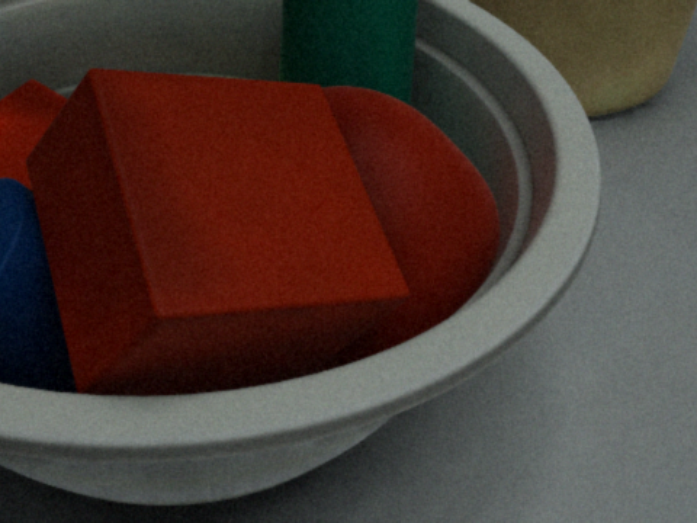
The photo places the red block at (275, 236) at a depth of 115 mm.
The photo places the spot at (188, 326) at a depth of 104 mm.
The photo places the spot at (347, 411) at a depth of 110 mm.
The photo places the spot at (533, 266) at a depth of 133 mm.
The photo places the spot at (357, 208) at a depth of 125 mm.
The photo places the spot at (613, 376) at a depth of 201 mm.
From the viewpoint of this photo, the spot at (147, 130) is 115 mm away.
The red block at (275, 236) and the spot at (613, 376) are 114 mm apart.
